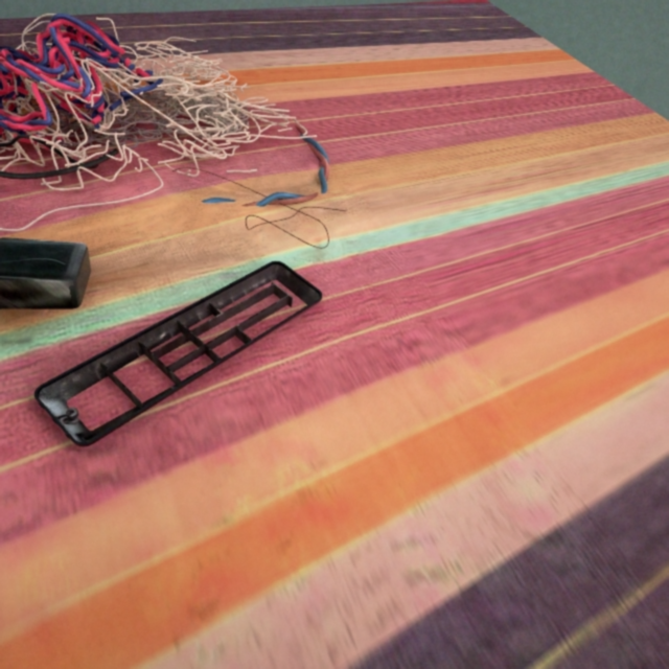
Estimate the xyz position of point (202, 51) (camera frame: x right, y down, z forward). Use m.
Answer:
(-0.145, -0.310, 0.654)

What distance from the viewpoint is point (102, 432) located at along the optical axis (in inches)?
12.26

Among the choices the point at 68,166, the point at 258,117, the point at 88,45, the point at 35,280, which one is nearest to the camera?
the point at 35,280

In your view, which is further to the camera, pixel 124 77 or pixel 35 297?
pixel 124 77

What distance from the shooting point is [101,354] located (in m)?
0.338

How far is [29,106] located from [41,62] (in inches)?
2.86

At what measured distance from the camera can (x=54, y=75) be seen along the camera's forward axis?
17.48 inches

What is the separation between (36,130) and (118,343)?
0.218m

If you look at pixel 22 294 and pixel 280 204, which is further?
pixel 280 204

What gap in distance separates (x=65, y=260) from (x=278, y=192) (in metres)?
0.178

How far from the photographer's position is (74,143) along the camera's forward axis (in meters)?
0.479

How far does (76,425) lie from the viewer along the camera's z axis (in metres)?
0.312

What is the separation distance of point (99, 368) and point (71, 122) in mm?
275

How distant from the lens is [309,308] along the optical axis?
39.6 centimetres

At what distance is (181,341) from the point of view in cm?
36.0

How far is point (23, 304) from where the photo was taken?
1.186 feet

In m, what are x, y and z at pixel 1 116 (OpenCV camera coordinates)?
(-0.251, -0.164, 0.450)
